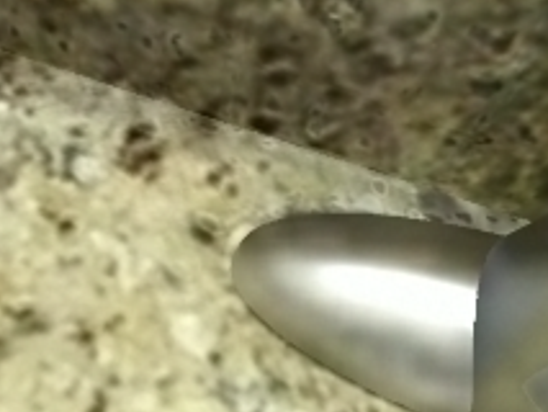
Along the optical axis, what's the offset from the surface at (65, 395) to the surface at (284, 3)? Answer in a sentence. Depth-wise, the surface at (284, 3) exceeds the surface at (65, 395) by 2.9 centimeters.
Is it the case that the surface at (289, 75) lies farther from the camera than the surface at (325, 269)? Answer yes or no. Yes.
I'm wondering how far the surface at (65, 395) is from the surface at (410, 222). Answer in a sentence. In the real scene, the surface at (410, 222) and the surface at (65, 395) are separated by 8.8 centimeters, point to point.
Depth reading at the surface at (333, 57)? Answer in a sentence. The surface at (333, 57) appears at a camera distance of 19.3 centimeters.
